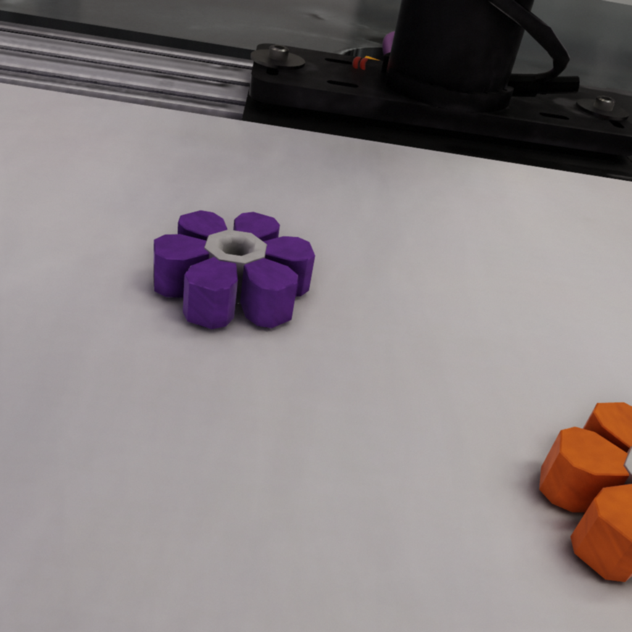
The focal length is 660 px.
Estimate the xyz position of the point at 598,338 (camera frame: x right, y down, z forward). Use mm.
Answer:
(87, 7, 204)

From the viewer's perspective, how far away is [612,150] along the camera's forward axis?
0.335 m

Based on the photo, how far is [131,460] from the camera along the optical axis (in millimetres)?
140

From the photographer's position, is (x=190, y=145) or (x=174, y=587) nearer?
(x=174, y=587)

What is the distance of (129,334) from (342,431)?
6.1 cm

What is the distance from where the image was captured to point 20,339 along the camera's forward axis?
0.164 m

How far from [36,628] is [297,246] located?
11.8cm

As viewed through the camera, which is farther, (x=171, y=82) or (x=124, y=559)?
(x=171, y=82)

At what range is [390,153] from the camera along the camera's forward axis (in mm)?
299

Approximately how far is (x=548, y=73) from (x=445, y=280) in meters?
0.175

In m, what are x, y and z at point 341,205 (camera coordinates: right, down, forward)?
(0.010, -0.041, 0.250)

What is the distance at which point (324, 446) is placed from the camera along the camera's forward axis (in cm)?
15.1

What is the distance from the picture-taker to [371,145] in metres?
0.304

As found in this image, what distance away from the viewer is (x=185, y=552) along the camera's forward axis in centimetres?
12.5

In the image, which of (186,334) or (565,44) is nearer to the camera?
(186,334)

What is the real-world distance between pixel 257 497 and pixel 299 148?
18.7 cm

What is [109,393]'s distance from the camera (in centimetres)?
15.4

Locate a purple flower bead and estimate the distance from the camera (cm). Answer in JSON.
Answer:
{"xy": [271, 279], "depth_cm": 17.8}
